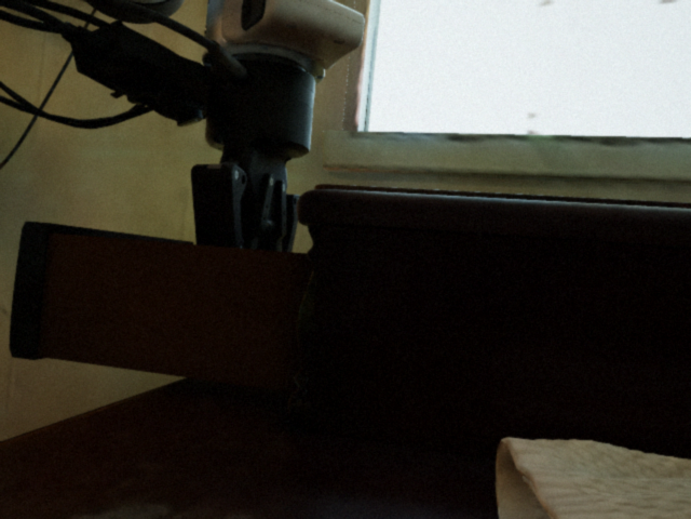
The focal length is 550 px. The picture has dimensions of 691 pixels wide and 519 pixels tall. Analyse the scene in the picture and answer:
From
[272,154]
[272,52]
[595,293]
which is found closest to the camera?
[595,293]

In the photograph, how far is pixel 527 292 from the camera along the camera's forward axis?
0.823 feet

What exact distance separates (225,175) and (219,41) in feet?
0.326

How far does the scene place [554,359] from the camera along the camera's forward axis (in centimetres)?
24.7

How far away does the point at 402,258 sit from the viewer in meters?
0.264

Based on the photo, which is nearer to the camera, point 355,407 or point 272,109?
point 355,407

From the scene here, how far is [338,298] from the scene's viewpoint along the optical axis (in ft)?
0.888

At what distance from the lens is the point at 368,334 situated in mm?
267

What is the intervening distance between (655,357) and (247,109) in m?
0.272

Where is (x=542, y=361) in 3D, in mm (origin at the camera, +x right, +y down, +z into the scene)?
(88, 46, 249)

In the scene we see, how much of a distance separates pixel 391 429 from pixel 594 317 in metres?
0.105

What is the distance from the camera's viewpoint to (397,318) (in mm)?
264

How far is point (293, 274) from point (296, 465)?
0.363 ft

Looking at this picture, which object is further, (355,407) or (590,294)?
(355,407)

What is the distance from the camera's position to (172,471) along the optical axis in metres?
0.206

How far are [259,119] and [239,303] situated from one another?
12.7 centimetres

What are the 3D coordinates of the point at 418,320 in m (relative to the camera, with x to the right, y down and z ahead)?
(0.034, 0.029, 0.262)

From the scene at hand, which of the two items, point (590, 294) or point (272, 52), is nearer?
point (590, 294)

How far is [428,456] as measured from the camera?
0.250 m

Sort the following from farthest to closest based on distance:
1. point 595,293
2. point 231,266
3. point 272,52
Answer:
point 272,52
point 231,266
point 595,293

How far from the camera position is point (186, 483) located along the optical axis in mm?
197

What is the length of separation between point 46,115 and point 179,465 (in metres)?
0.409

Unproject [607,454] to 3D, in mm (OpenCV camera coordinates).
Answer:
(77, 57, 163)
